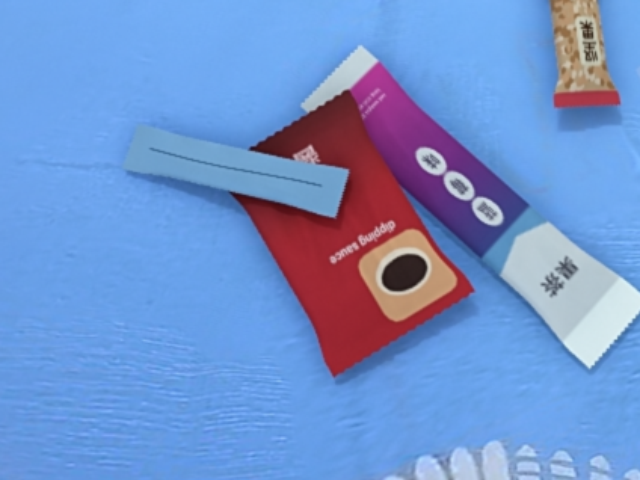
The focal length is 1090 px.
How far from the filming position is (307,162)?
44.7cm

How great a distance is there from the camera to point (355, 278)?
43.7 centimetres

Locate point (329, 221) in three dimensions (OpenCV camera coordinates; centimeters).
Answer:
(0.4, -0.8, 44.2)

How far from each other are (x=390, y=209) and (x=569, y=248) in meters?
0.075

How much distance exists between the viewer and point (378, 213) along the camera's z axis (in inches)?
17.32

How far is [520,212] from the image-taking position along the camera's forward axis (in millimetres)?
446

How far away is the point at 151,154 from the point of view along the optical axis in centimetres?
45.8

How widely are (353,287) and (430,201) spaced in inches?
1.92

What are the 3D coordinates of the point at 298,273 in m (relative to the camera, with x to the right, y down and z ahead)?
(-0.009, 0.014, 0.442)

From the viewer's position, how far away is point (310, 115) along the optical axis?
455 millimetres

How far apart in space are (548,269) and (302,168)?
0.351ft

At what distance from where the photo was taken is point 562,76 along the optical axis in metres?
0.456

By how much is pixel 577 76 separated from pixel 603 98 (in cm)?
1.5

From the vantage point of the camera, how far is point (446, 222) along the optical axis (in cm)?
44.8
